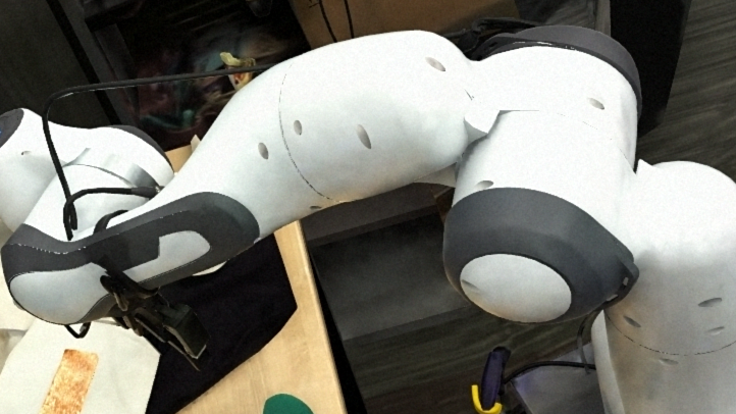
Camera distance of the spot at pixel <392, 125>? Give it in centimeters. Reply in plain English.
I'd say 62.3 centimeters.
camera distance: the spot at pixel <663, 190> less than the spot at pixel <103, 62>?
Yes
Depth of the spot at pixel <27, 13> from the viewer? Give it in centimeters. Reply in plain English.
166.5 centimeters from the camera.
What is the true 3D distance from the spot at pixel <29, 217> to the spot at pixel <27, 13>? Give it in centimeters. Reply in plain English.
Around 97.2 centimeters, point to point.
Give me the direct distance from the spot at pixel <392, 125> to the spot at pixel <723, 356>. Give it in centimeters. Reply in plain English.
Just about 28.6 centimeters.
